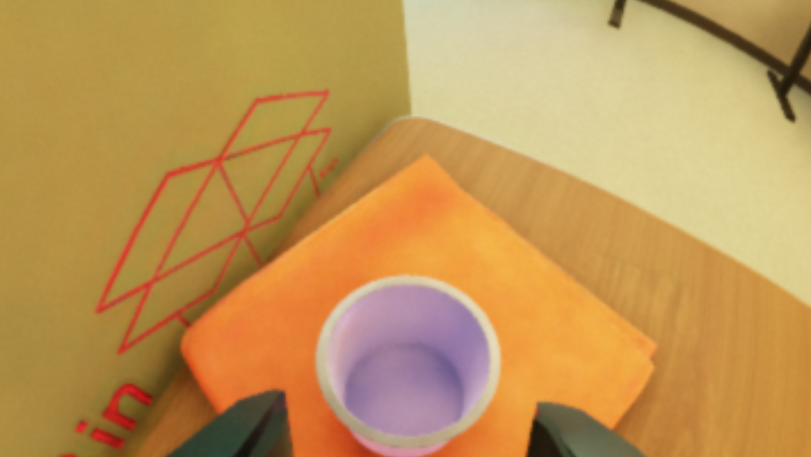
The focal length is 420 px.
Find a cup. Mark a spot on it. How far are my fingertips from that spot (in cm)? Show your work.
Where the fingertips would meet: at (411, 444), depth ≈ 9.2 cm
Cup: at (394, 341), depth ≈ 15.6 cm
Ahead = object depth - fingertip depth = 15.6 - 9.2 = 6.4 cm
Right of the fingertips ≈ -0.3 cm
Down from the fingertips ≈ -1.4 cm
Distance = sqrt(ahead^2 + right^2 + down^2) = sqrt(6.4^2 + (-0.3)^2 + (-1.4)^2) = 6.6 cm
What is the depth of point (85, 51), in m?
0.085
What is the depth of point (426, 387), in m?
0.148
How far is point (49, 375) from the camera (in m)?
0.107
